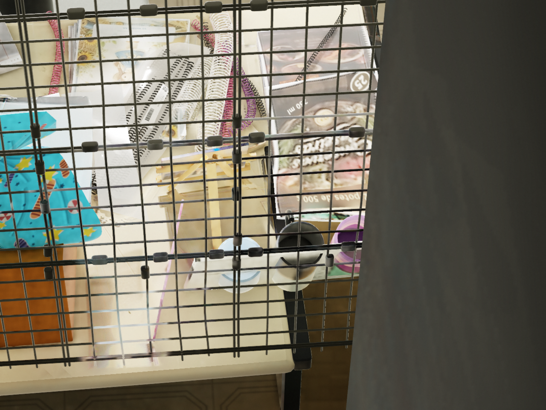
Camera distance of the spot at (344, 341)?
roughly 318 cm
What distance separates the spot at (121, 334) from the camera?
roughly 311 cm
Between the spot at (344, 341) and the spot at (375, 241), what's the distance?
roughly 51 cm
Let me know the depth of the spot at (375, 241).
roughly 270 cm
